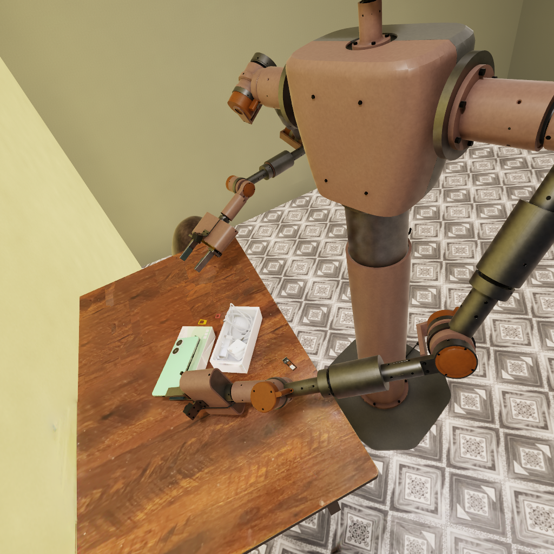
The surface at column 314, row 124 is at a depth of 72.6 cm.
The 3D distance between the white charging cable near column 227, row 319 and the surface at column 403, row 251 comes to 50.7 cm.
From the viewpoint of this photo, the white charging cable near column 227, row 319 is 99.4 cm away.
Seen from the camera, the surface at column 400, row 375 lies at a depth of 57.9 cm.
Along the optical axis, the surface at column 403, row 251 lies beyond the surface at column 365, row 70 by 35.4 cm.
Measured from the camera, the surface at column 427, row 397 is 145.3 cm away.
